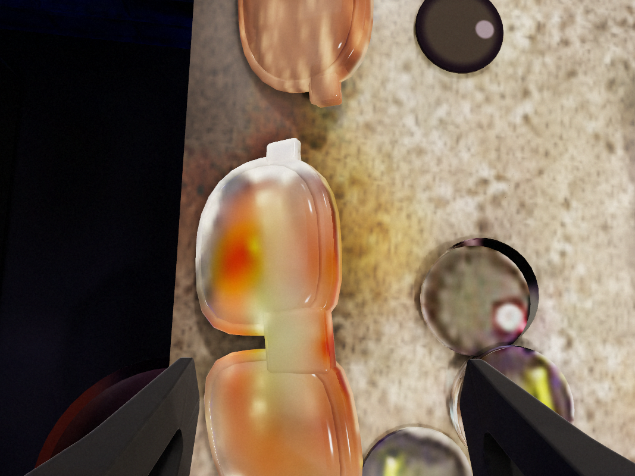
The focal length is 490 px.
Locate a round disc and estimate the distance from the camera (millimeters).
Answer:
(471, 285), 172 millimeters

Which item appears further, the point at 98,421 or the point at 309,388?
the point at 98,421

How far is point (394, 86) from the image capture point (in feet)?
0.60

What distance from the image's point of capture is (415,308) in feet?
0.57

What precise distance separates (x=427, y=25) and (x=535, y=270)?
98mm

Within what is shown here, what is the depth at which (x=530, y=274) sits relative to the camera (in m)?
0.18

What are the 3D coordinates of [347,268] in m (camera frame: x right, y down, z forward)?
(0.010, 0.011, 0.173)

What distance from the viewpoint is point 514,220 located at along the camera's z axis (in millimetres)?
183

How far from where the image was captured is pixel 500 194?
183 mm

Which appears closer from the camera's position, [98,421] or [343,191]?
[343,191]

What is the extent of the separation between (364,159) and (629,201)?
4.01 inches

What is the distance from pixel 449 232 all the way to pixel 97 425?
24.56 inches

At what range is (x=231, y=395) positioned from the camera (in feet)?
0.50

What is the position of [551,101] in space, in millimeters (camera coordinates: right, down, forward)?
(88, -52, 190)

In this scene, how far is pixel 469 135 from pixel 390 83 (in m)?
0.04

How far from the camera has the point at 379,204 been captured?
0.581 ft

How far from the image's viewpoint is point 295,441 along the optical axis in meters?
0.14
